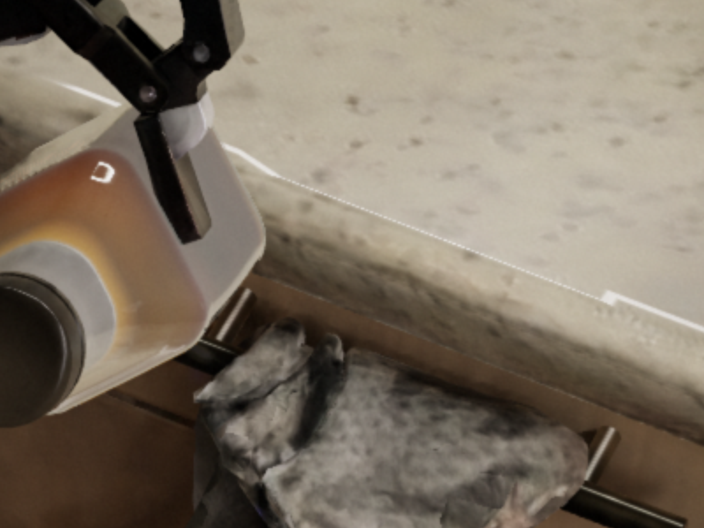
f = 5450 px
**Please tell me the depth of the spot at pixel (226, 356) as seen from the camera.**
About 1.80 m.

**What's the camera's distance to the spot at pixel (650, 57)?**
About 1.79 m.

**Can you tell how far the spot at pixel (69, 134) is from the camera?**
About 1.60 m.

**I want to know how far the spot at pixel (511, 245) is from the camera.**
About 1.73 m.

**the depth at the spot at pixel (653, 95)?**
About 1.78 m.

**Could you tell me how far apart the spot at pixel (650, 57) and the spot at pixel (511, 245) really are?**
About 0.10 m.

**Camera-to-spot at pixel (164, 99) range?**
About 1.51 m.

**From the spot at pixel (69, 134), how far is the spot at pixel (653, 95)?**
About 0.25 m.

